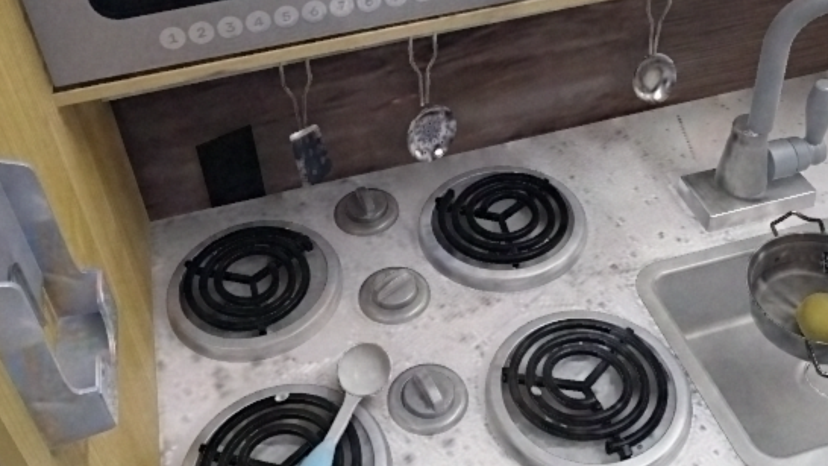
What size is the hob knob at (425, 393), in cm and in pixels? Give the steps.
True span ~ 3.4 cm
Edge pixels: (403, 393), (454, 393)
Span in pixels = 454 - 403 = 51 px
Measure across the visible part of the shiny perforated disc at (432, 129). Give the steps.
True span ~ 4.7 cm
Edge pixels: (418, 159), (445, 106)
Span in pixels = sqrt((445 - 418)**2 + (159 - 106)**2) = 59 px
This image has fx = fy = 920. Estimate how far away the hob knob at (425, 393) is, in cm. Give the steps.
Depth = focal length * true span / span in pixels = 920 * 3.4 / 51 = 61.3 cm
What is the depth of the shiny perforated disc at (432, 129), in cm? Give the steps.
Depth = focal length * true span / span in pixels = 920 * 4.7 / 59 = 73.3 cm
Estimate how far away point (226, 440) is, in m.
0.601
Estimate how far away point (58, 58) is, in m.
0.506
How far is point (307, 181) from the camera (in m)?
0.713
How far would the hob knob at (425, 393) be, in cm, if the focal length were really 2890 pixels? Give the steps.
Depth = focal length * true span / span in pixels = 2890 * 3.4 / 51 = 192.7 cm
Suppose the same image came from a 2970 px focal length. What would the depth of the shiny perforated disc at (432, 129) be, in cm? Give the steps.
Depth = focal length * true span / span in pixels = 2970 * 4.7 / 59 = 236.6 cm
